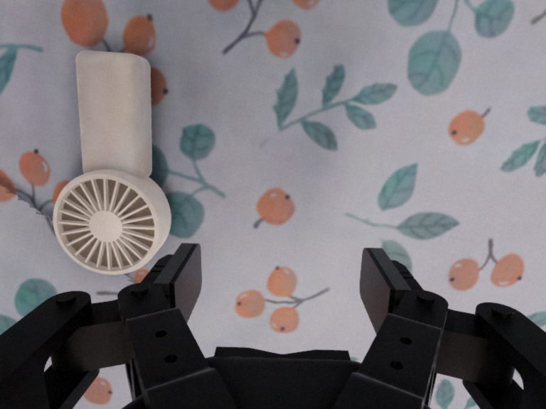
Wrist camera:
Going 140 mm along the direction the fingers point: short of the white handheld fan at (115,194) still? Return a boolean.

false

Compute the x-y correction (gripper frame, no approach) needed to point the gripper at the white handheld fan. In mm, please.

left 92 mm; up 16 mm

Would you say the spot at (85,246) is less than 300 mm from the gripper's fingertips? Return a boolean.

true

From the wrist camera's point of view, how high or low is the spot at (105,88) relative to the gripper's aim, in mm?

up 72 mm

Tell me whether the spot at (105,88) sits left of the fingers. Return a boolean.

true

Need to align with the spot at (87,110): what's my horizontal and vertical correction, in mm?

left 106 mm; up 61 mm

How much reach is still needed along the approach axis to get level with the spot at (87,110), in mm?

67 mm

